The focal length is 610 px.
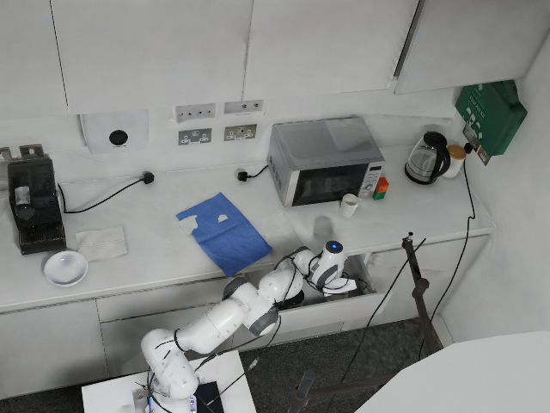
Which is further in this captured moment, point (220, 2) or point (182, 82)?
point (182, 82)

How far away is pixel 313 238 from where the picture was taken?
2.663 meters

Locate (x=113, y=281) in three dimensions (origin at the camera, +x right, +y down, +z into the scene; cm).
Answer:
(-63.4, 29.4, 239.6)

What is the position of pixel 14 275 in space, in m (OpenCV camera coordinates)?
(-1.004, 0.266, 2.357)

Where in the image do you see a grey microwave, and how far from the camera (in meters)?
(306, 159), 2.609 meters

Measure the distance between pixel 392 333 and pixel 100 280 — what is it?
1756mm

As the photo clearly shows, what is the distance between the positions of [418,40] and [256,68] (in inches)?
23.10

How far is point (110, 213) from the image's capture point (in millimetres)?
2609

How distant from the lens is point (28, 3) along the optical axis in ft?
5.640

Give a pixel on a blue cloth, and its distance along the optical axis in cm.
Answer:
[242, 248], 257.3 cm

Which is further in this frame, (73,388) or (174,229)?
(73,388)

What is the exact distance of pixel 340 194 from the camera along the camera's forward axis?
2769 millimetres

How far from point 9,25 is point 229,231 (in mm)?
1210

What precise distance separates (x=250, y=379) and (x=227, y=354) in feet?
2.639

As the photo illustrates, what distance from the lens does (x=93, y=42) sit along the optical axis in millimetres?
1868

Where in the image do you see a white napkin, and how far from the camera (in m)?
(291, 239), 2.641 m

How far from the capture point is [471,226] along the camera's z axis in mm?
2829

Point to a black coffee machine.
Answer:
(27, 206)

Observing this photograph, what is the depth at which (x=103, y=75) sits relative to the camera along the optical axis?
1.968 m

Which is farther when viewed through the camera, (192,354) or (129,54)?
(192,354)

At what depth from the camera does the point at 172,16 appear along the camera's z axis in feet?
6.151
